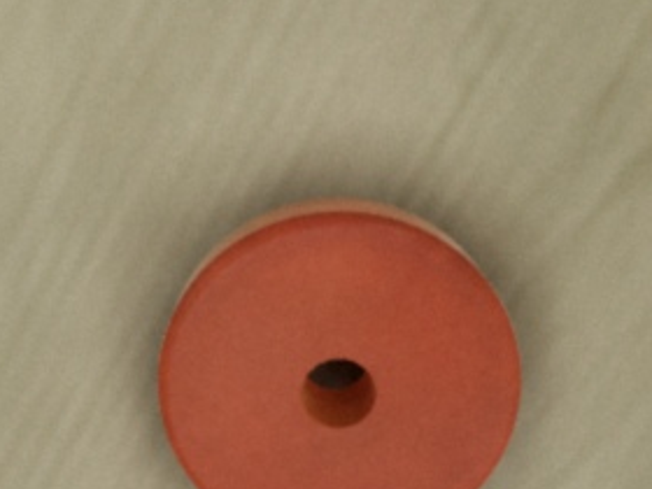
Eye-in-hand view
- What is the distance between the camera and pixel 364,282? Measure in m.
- 0.08 metres
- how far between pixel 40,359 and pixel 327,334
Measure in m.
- 0.03 metres
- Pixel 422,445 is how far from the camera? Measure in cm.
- 9 centimetres
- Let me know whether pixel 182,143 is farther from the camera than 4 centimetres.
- yes
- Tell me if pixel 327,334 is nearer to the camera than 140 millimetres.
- yes
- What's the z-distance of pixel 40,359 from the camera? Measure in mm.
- 96 millimetres
